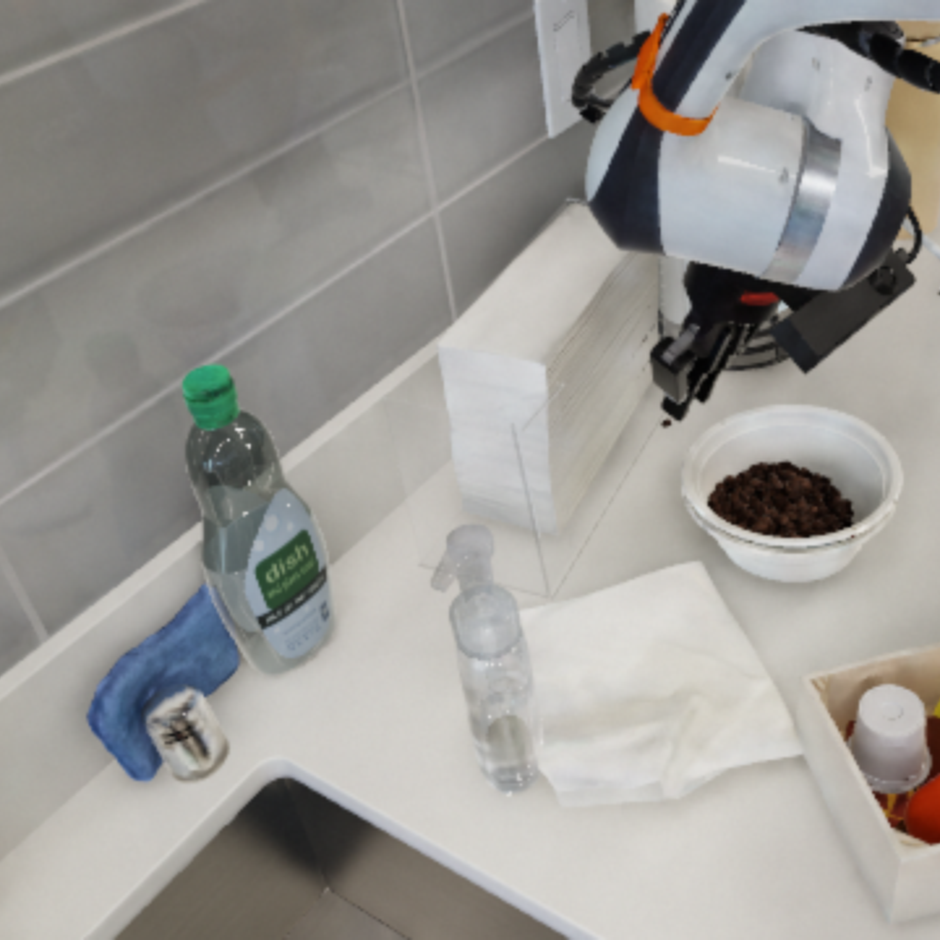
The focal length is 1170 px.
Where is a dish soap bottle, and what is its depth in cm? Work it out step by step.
Position in the image: (270, 591)
Opposite edges: (201, 560), (317, 522)
Apparent span = sqrt((317 - 201)^2 + (560 - 522)^2) = 122 px
Real span: about 7.8 cm
Distance = focal length * real span / apparent span = 1170 * 7.8 / 122 = 74.8 cm
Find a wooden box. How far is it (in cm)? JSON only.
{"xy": [865, 829], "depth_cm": 63.9}
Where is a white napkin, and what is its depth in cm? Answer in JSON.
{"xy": [674, 669], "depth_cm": 76.8}
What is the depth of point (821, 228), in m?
0.65
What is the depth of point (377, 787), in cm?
73.2
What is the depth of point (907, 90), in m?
1.12
